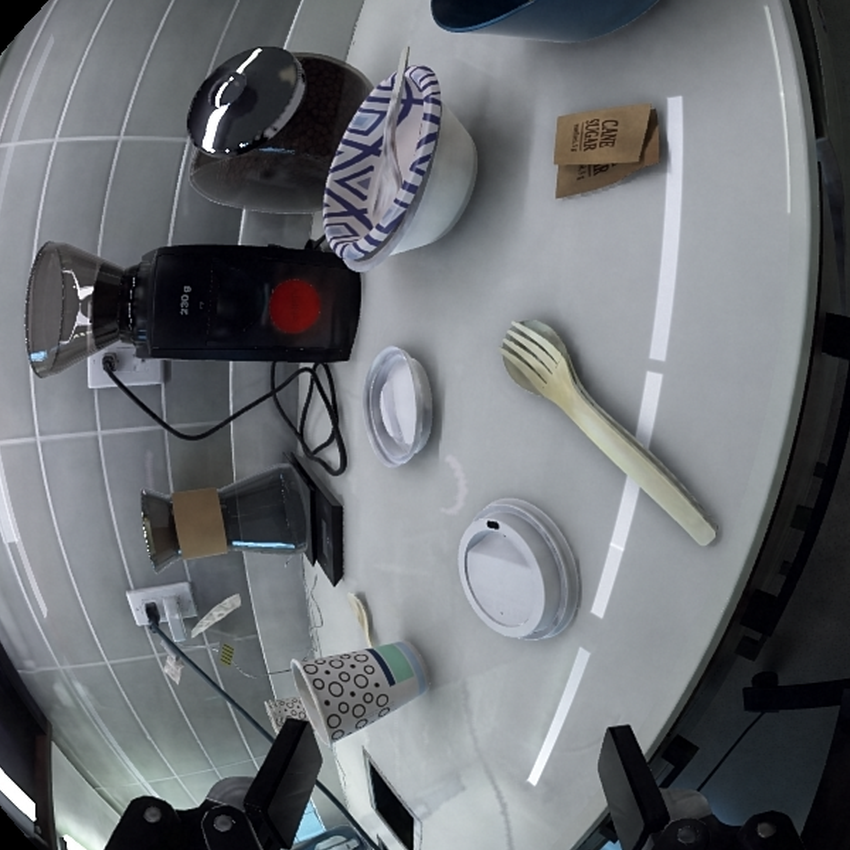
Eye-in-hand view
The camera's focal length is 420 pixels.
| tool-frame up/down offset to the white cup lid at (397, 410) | 3.2 in up |
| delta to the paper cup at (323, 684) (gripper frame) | 4.9 in left, 5.5 in down and 6.4 in forward |
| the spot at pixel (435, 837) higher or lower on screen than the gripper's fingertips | lower |
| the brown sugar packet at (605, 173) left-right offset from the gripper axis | 2.7 in right |
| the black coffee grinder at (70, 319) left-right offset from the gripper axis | 13.8 in left |
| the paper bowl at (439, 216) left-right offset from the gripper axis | 0.7 in left |
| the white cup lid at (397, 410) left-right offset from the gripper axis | 2.4 in left |
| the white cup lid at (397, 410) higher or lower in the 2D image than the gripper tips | higher |
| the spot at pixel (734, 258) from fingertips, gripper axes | 4.3 in right, 6.2 in up and 1.9 in forward |
